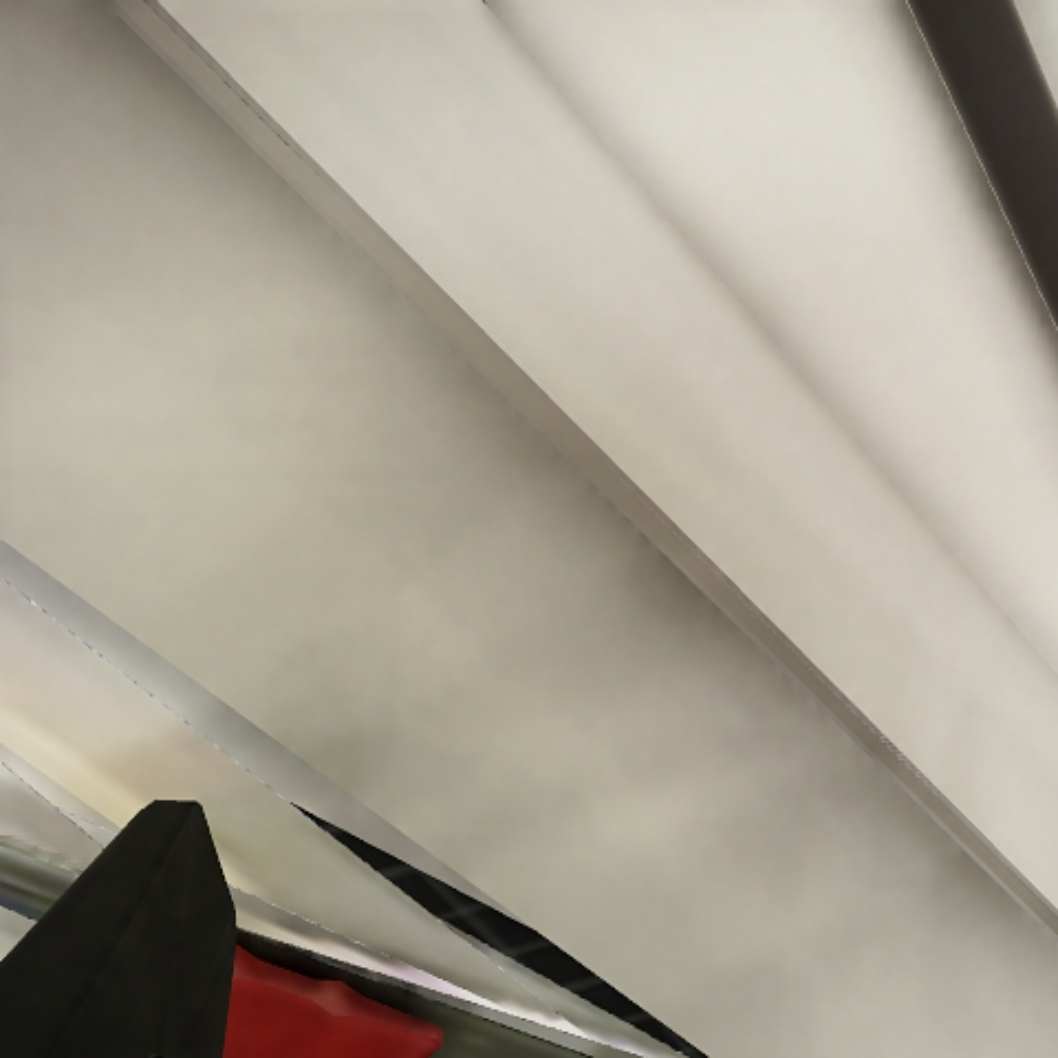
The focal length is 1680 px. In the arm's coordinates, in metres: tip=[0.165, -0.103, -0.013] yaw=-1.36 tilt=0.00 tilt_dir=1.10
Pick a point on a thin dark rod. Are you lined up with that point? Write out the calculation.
Thin dark rod: pixel (1006, 133)
Going straight down, the gripper lands at: (672, 392)
Offset right in the picture ~ 0.025 m
Offset up in the picture ~ 0.029 m
Picture right, in the arm's axes = (cos(yaw), sin(yaw)) = (cos(-1.36), sin(-1.36)) = (0.209, -0.978)
Picture up, in the arm's axes = (-sin(yaw), cos(yaw)) = (0.978, 0.209)
Move = offset right * picture right + offset up * picture up = 0.025 * (0.209, -0.978) + 0.029 * (0.978, 0.209) = (0.034, -0.018) m
New position = tip + move = (0.165, -0.103) + (0.034, -0.018) = (0.199, -0.121) m
Length of the move = sqrt(0.034**2 + (-0.018)**2) = 0.038 m
Lined up (within 0.02 m)? 0.038 >= 0.02, so no
